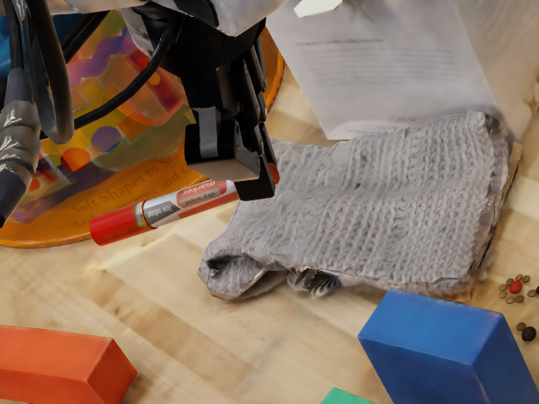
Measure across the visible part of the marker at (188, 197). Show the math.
Actual span ≈ 1.7 cm
Edges: (185, 187), (194, 214)
Span in the image = √((194 - 185)² + (214 - 187)²) = 28 px
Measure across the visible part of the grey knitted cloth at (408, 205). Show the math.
Actual span ≈ 18.8 cm
Edges: (236, 204), (505, 206)
Span in the image = √((505 - 236)² + (206 - 204)²) = 269 px
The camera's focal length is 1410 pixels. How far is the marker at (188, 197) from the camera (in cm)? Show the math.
Depth = focal length · actual span / span in the image = 1410 · 1.7 / 28 = 85.6 cm
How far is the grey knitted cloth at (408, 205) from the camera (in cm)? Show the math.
Depth = focal length · actual span / span in the image = 1410 · 18.8 / 269 = 98.5 cm
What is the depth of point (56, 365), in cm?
91.6
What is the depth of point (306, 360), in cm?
88.1
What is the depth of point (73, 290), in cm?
103.1
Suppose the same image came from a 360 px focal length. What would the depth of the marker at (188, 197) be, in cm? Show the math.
Depth = focal length · actual span / span in the image = 360 · 1.7 / 28 = 21.9 cm
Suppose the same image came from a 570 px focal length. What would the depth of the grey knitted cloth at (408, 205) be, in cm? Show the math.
Depth = focal length · actual span / span in the image = 570 · 18.8 / 269 = 39.8 cm
